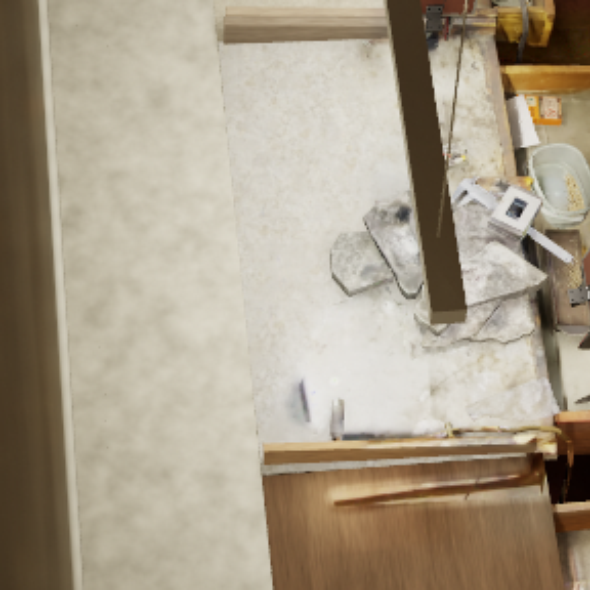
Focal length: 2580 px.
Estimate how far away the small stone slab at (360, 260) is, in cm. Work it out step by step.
Actual span: about 9.3 cm
Opposite edges: (331, 275), (378, 252)
Apparent span = sqrt((378 - 331)^2 + (275 - 252)^2) = 52 px
Distance from the camera = focal length * actual span / apparent span = 2580 * 9.3 / 52 = 461.4 cm
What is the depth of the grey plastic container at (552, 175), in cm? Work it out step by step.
Actual span: about 15.9 cm
Opposite edges: (545, 145), (580, 223)
Apparent span = sqrt((580 - 545)^2 + (223 - 145)^2) = 85 px
Distance from the camera = focal length * actual span / apparent span = 2580 * 15.9 / 85 = 482.6 cm
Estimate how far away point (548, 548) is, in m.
4.21
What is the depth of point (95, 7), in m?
4.68
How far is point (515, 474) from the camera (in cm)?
426.8
